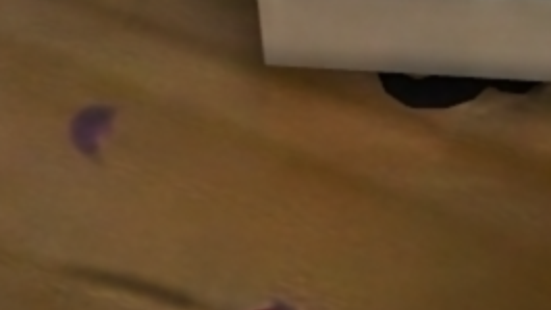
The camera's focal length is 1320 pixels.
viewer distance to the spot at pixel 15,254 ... 6.3 inches
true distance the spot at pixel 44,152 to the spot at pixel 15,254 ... 0.6 inches
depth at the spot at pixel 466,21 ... 6.5 inches
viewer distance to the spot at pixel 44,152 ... 6.7 inches
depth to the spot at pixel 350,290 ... 6.0 inches
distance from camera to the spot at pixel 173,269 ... 6.2 inches
